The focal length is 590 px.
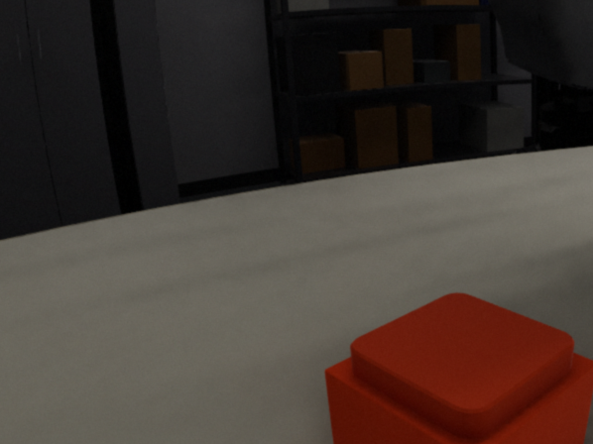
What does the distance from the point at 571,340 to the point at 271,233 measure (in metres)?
0.15

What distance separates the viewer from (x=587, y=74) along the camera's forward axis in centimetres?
44.5

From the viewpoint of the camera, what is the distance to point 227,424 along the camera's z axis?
0.11 metres

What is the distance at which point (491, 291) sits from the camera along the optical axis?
0.15 metres

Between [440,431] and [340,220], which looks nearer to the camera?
[440,431]

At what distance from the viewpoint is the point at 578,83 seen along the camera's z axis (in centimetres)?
45.1

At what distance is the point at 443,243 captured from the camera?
0.626 ft

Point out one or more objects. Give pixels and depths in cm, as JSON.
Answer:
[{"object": "orange square block", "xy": [428, 417], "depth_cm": 7.5}]

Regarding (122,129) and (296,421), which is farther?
(122,129)

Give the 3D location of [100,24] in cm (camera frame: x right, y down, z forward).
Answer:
(-33.7, -33.6, 92.8)

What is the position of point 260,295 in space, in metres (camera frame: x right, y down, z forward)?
(-0.010, 0.021, 0.168)

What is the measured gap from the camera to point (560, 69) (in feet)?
1.48

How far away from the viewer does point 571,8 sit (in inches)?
16.32

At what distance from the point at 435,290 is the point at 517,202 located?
0.09m

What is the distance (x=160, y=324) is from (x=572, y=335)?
108 millimetres

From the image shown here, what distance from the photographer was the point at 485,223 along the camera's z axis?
8.07 inches

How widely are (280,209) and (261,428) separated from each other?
0.14 m
